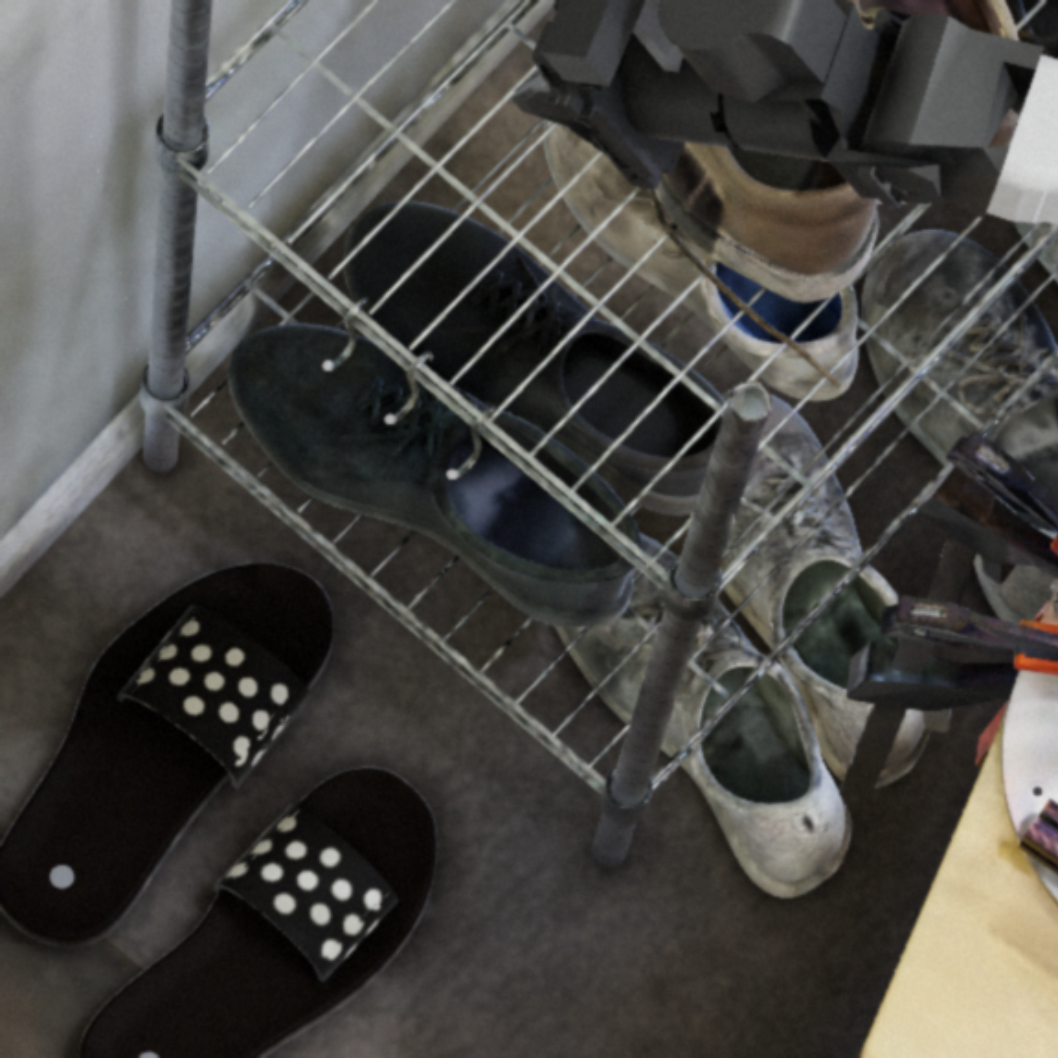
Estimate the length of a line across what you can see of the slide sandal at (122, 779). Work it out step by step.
Actual size ~ 28.8 cm
Opposite edges: (9, 921), (292, 567)
Size in pixels = sqrt((292 - 9)**2 + (921 - 567)**2) = 453 px
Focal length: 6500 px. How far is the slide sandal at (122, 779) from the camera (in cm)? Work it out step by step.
Depth = focal length * actual size / size in pixels = 6500 * 28.8 / 453 = 413.2 cm
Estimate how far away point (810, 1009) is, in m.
4.090
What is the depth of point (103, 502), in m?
4.134
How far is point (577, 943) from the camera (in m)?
4.084
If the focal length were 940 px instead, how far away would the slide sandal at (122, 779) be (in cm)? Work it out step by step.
Depth = focal length * actual size / size in pixels = 940 * 28.8 / 453 = 59.8 cm
